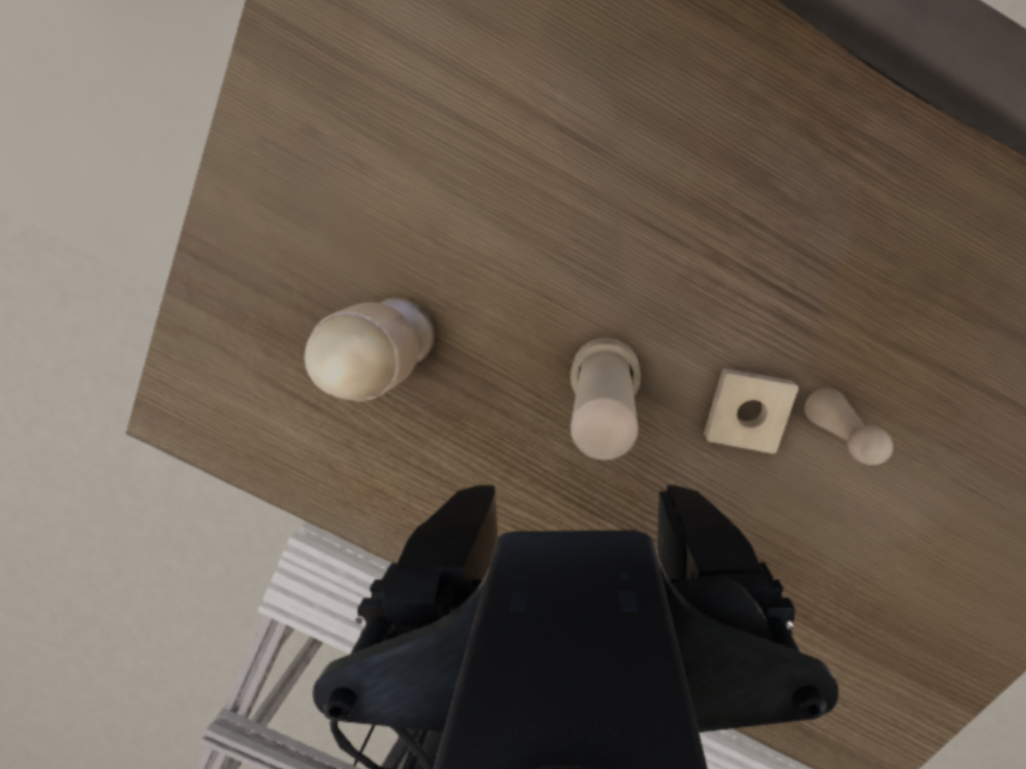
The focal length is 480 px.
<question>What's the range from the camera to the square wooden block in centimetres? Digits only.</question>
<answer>28.0</answer>
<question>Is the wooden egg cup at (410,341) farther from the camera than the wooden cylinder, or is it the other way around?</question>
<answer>wooden egg cup</answer>
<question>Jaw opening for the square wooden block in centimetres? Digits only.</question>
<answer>4.5</answer>
